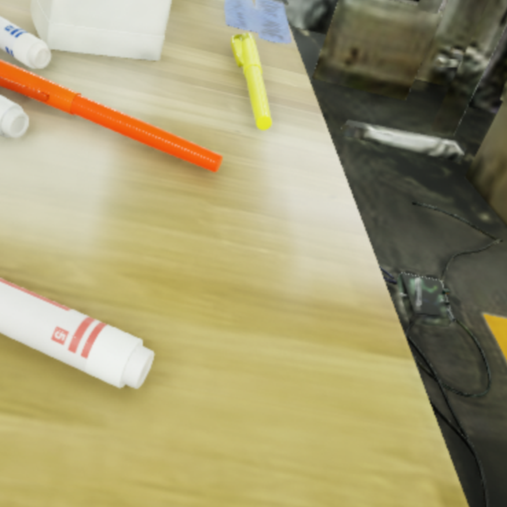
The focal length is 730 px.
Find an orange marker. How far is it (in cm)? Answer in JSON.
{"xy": [124, 120], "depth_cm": 33.3}
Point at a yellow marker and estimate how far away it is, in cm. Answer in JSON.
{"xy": [254, 85], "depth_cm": 41.1}
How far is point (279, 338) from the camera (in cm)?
24.4
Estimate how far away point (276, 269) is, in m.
0.278
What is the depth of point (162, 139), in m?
0.329
